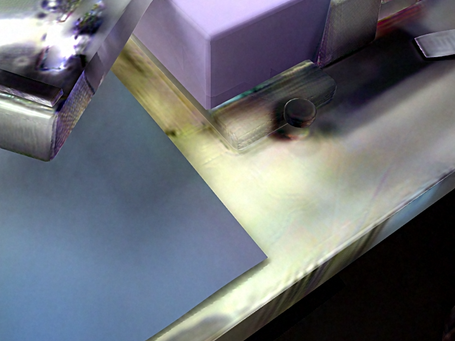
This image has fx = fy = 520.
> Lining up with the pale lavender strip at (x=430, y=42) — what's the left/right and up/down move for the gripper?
0.175 m to the right; 0.007 m up
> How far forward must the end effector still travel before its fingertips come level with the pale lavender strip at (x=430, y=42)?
0.325 m
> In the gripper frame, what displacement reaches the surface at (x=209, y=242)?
0.005 m to the left; 0.084 m down; 0.169 m forward
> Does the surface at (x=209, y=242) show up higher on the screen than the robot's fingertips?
yes
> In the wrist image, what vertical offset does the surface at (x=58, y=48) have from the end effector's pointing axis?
0.030 m up
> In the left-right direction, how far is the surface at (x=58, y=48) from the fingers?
0.084 m to the left
